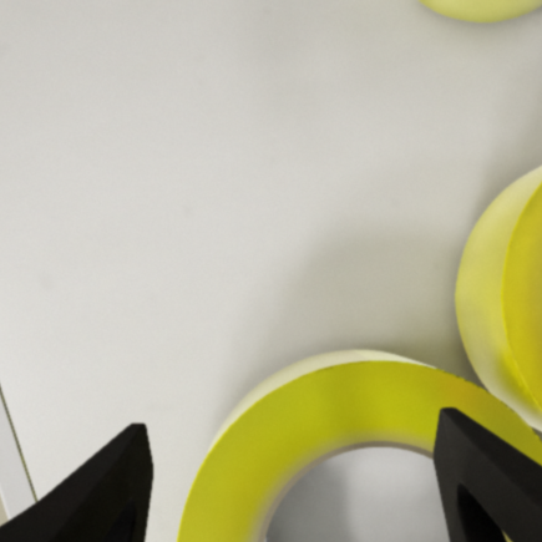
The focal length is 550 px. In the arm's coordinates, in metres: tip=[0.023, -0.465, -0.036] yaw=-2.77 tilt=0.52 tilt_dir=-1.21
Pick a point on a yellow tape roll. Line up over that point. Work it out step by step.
Yellow tape roll: pixel (521, 246)
Going straight down, the gripper lands at: (286, 392)
Error right in the picture ≈ 0.077 m
Error up in the picture ≈ 0.046 m
Picture right, in the arm's axes = (cos(yaw), sin(yaw)) = (cos(-2.77), sin(-2.77)) = (-0.932, -0.363)
Picture up, in the arm's axes = (-sin(yaw), cos(yaw)) = (0.363, -0.932)
Move = error right × picture right + error up × picture up = 0.077 × (-0.932, -0.363) + 0.046 × (0.363, -0.932) = (-0.055, -0.071) m
New position = tip + move = (0.023, -0.465) + (-0.055, -0.071) = (-0.032, -0.536) m
Distance to move = √((-0.055)² + (-0.071)²) = 0.090 m
Lined up already (within 0.02 m)? 0.090 ≥ 0.02, so no
